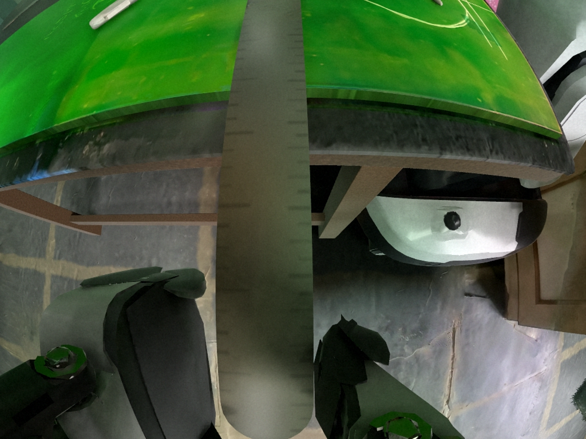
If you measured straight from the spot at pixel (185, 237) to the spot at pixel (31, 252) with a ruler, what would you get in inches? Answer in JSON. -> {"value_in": 41.2}
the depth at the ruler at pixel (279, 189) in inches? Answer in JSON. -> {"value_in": 3.1}
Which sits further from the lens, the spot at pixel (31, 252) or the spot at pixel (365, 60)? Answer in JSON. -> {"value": "spot at pixel (31, 252)"}
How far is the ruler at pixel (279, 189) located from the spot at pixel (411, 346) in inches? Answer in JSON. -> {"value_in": 39.4}
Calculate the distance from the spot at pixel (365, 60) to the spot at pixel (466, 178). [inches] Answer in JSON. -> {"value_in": 26.6}
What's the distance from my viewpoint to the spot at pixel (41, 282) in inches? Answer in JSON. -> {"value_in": 34.3}
